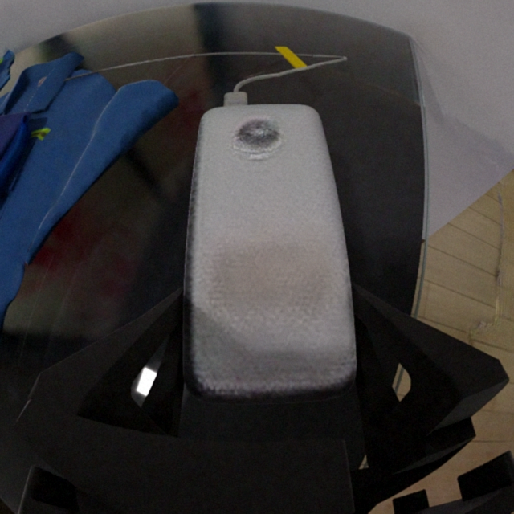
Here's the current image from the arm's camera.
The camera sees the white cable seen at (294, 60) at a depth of 19.8 cm.
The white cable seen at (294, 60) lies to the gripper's right.
